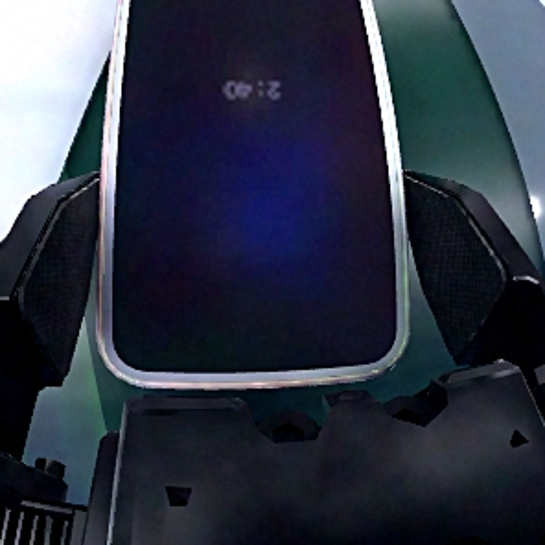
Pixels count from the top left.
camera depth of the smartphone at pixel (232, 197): 9.6 centimetres
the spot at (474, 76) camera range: 17.1 centimetres
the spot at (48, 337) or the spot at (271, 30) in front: the spot at (48, 337)
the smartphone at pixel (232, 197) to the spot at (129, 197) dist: 2.5 centimetres
